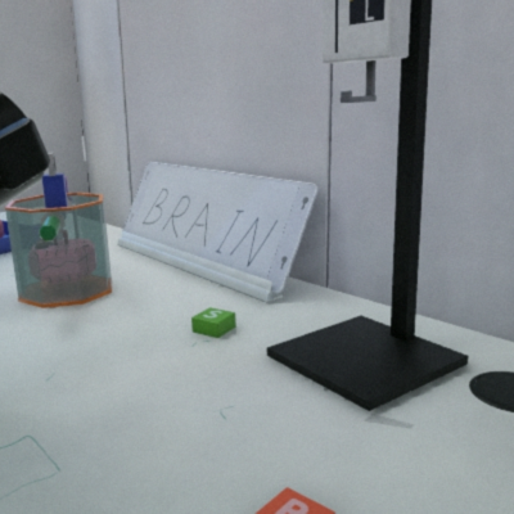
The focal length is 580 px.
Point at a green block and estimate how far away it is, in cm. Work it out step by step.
Position in the image: (220, 327)
Edge pixels: (191, 318), (236, 327)
Span in pixels = √((236 − 191)² + (327 − 318)²) = 46 px
Actual span ≈ 4.2 cm
Distance = focal length × actual span ÷ span in pixels = 580 × 4.2 ÷ 46 = 53.0 cm
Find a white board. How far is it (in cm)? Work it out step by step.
Position in the image: (194, 226)
Edge pixels: (197, 275), (233, 172)
Span in pixels = √((233 − 197)² + (275 − 172)²) = 109 px
Actual span ≈ 13.5 cm
Distance = focal length × actual span ÷ span in pixels = 580 × 13.5 ÷ 109 = 71.8 cm
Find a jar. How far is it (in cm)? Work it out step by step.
Position in the image: (84, 260)
Edge pixels: (55, 208), (64, 305)
Span in pixels = √((64 − 55)² + (305 − 208)²) = 97 px
Actual span ≈ 10.2 cm
Distance = focal length × actual span ÷ span in pixels = 580 × 10.2 ÷ 97 = 61.0 cm
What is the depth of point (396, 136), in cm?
54.3
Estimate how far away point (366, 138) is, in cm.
56.7
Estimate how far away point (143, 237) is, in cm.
81.5
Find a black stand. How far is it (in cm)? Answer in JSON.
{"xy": [382, 356], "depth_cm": 44.6}
